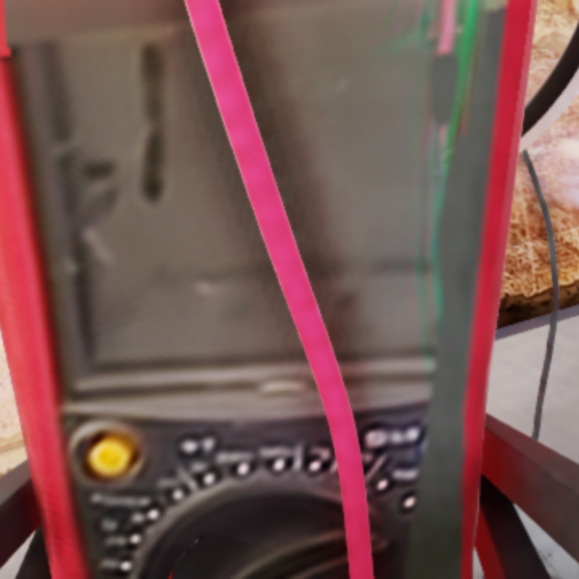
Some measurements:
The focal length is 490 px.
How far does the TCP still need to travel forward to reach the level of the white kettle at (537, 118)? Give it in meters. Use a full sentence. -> The approach-axis offset between the TCP and the white kettle at (537, 118) is 0.160 m.
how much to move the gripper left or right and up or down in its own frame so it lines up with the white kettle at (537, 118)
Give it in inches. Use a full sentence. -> The sideways and vertical offset from the gripper's axis to the white kettle at (537, 118) is 5.1 in right and 1.9 in up.
